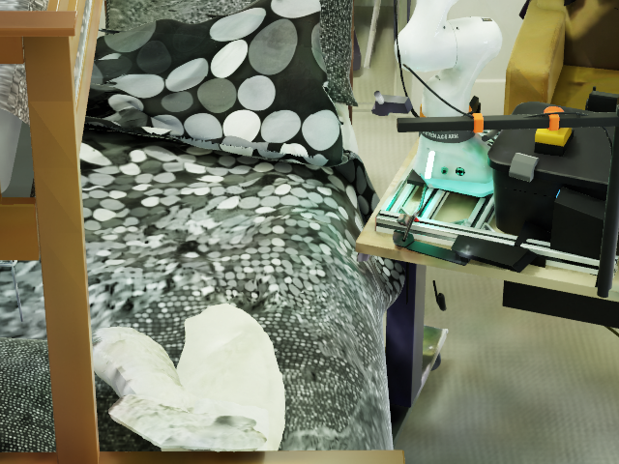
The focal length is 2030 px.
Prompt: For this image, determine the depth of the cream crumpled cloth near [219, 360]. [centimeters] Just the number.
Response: 418

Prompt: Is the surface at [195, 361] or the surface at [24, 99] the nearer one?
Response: surface at [24, 99]

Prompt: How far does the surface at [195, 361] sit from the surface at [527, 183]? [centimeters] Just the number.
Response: 92

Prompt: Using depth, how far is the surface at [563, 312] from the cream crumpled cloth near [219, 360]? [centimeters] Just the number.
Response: 95

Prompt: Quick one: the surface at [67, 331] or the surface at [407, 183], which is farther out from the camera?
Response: surface at [407, 183]

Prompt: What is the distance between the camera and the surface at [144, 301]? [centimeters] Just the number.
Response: 443

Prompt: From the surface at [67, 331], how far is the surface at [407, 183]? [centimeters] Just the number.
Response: 144

